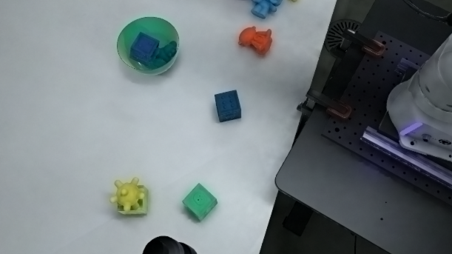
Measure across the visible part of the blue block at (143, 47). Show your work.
Actual size: about 7.3 cm
Endpoints: (137, 61), (149, 36)
Size in pixels = sqrt((149 - 137)^2 + (61 - 36)^2) = 28 px
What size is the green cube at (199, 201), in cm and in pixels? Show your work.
Actual size: about 5.6 cm
Endpoints: (191, 211), (209, 192)
Size in pixels = sqrt((209 - 191)^2 + (211 - 192)^2) = 26 px
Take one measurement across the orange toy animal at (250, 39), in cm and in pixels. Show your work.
Actual size: about 8.6 cm
Endpoints: (238, 37), (271, 43)
Size in pixels = sqrt((271 - 238)^2 + (43 - 37)^2) = 34 px
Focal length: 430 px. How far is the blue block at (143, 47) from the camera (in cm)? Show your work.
Distance = focal length * actual size / size in pixels = 430 * 7.3 / 28 = 112.1 cm
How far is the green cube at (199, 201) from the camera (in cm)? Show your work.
Distance = focal length * actual size / size in pixels = 430 * 5.6 / 26 = 92.6 cm
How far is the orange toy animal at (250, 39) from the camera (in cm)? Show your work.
Distance = focal length * actual size / size in pixels = 430 * 8.6 / 34 = 108.8 cm
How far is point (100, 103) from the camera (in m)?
1.09
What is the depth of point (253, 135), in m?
1.06
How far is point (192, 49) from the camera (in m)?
1.15
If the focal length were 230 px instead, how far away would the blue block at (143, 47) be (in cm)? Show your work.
Distance = focal length * actual size / size in pixels = 230 * 7.3 / 28 = 60.0 cm
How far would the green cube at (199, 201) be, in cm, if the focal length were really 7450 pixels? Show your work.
Distance = focal length * actual size / size in pixels = 7450 * 5.6 / 26 = 1604.6 cm
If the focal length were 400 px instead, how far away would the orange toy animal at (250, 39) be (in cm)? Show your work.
Distance = focal length * actual size / size in pixels = 400 * 8.6 / 34 = 101.2 cm
